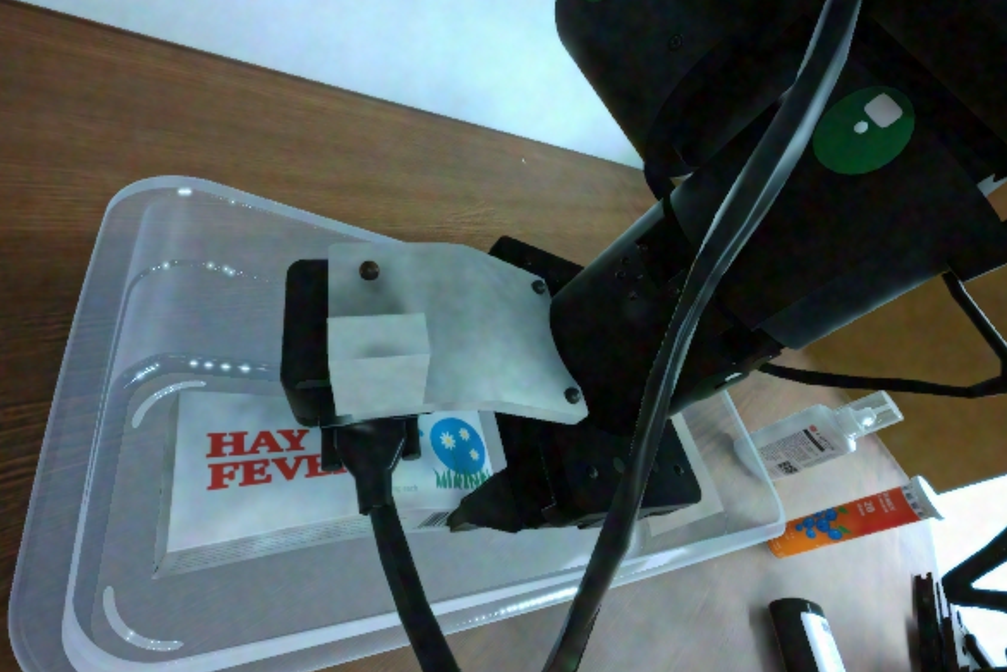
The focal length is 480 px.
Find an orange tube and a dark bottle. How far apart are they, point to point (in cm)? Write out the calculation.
Orange tube: at (901, 507), depth ~ 38.3 cm
Dark bottle: at (803, 624), depth ~ 36.3 cm
Offset across the image ~ 12.0 cm
Depth offset = 38.3 - 36.3 = 2.0 cm
Total distance = sqrt(offset across the image**2 + depth offset**2) = sqrt(12.0**2 + 2.0**2) = 12.2 cm
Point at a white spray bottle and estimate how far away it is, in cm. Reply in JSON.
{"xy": [777, 452], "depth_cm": 48.3}
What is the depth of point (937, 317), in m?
0.89
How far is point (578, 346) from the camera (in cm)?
14.2
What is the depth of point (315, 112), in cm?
35.5
